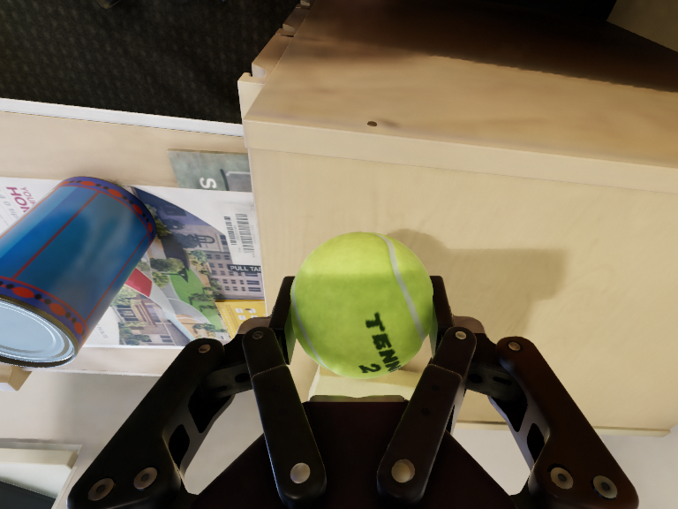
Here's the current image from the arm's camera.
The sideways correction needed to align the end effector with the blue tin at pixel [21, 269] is 18.9 cm left.
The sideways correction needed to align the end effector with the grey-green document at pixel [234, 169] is 9.6 cm left.
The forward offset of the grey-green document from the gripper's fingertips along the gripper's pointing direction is 10.9 cm.
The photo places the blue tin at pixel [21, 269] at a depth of 20.3 cm.
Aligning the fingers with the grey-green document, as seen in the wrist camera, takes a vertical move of 2.3 cm up.
